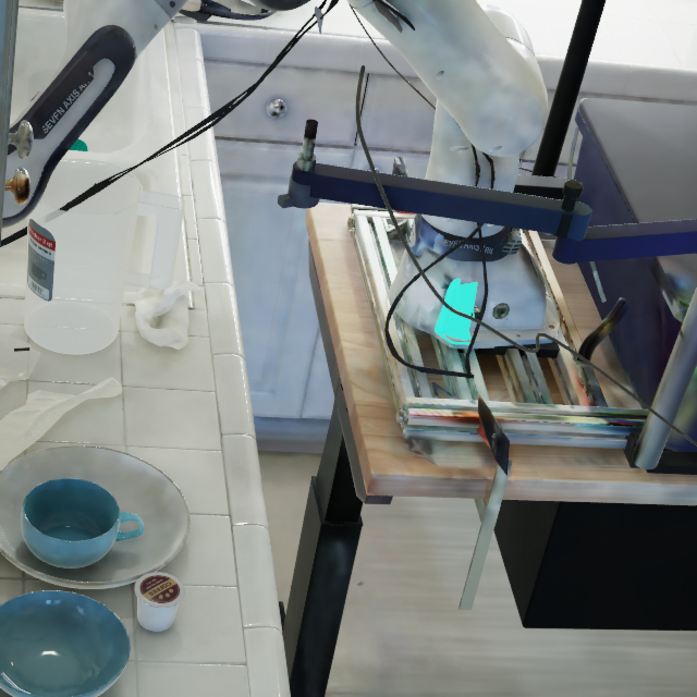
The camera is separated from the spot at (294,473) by 3.53 meters.
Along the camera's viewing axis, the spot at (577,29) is 2.56 meters out.
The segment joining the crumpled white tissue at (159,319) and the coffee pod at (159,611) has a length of 0.54 meters.
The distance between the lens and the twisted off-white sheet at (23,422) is 2.07 meters.
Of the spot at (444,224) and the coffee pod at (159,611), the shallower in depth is the coffee pod at (159,611).
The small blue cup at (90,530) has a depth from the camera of 1.93 meters.
